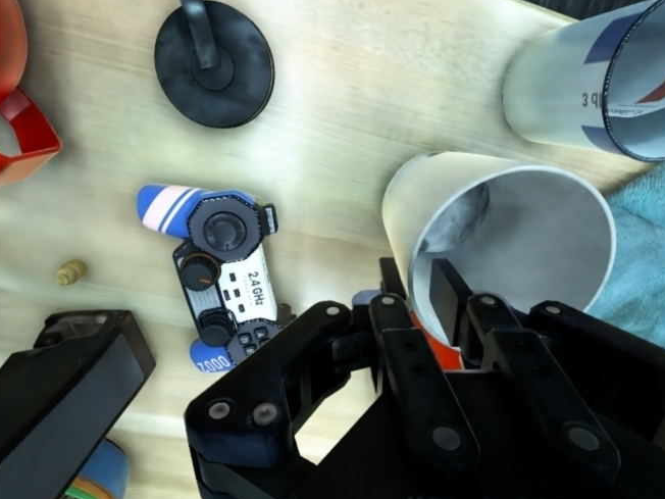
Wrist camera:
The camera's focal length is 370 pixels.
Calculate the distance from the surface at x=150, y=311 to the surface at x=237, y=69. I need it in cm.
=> 19.9
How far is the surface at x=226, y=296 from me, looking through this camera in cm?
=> 25.8
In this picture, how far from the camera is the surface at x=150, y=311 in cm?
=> 30.3
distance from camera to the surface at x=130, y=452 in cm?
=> 36.0
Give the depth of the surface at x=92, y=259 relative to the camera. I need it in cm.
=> 28.4
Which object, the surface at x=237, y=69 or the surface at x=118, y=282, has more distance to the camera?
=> surface at x=118, y=282
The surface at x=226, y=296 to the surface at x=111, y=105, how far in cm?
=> 14.5
